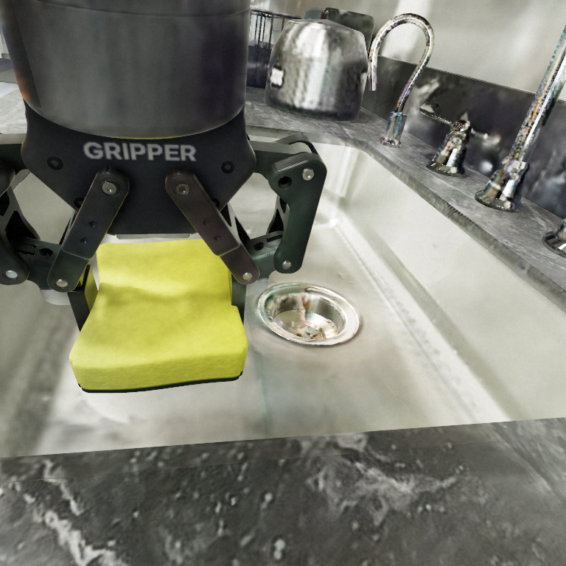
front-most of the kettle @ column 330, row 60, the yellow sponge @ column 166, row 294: the yellow sponge
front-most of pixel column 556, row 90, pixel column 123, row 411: pixel column 123, row 411
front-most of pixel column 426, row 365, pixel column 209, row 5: pixel column 209, row 5
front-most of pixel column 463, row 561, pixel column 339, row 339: pixel column 463, row 561
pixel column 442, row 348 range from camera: 39.7cm
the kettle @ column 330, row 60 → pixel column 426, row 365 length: 49.3cm
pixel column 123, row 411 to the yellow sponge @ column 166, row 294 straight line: 14.5cm
